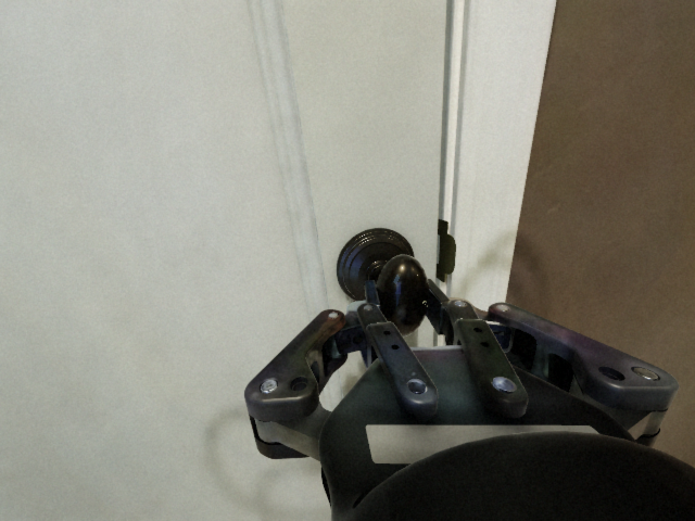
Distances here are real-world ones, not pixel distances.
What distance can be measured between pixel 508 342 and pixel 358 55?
18.6 centimetres

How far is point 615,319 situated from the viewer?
286mm

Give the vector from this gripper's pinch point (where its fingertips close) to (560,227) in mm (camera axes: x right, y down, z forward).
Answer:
(165, -53, 52)

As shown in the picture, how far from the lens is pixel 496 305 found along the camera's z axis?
0.119 meters

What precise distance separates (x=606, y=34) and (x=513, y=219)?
0.458 feet

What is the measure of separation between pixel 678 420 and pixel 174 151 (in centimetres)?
83.0

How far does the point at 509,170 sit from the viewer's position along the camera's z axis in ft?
0.607

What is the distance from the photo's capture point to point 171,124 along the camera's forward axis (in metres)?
0.152

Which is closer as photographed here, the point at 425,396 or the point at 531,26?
the point at 425,396

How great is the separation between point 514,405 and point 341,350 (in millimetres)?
73

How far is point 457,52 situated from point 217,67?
15.7 cm

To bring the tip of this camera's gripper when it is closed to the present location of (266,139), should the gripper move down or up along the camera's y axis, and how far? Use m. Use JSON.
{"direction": "up", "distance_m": 0.106}

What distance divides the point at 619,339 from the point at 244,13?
504mm

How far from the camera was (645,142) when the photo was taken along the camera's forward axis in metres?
0.207

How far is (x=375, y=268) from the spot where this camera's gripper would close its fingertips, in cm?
2.5

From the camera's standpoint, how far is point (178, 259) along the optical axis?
18.2 cm

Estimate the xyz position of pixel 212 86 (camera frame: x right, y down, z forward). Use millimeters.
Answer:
(-85, -110, 149)

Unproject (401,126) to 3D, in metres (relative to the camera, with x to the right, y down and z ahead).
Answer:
(0.038, -0.095, 0.168)

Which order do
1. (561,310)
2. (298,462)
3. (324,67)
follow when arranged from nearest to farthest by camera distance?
(324,67) < (561,310) < (298,462)

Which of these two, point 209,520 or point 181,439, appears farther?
point 209,520

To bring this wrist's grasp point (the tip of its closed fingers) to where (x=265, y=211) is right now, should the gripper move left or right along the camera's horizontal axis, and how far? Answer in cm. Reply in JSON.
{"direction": "left", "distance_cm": 9.9}

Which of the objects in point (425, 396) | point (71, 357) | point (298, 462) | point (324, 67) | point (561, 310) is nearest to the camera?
point (425, 396)

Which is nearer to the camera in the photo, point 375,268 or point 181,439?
point 375,268

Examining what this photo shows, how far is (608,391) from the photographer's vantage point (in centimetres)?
7.1

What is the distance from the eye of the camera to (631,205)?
0.229 metres

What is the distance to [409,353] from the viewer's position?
82 millimetres

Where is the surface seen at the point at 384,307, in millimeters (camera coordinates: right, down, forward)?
(23, 29, 144)
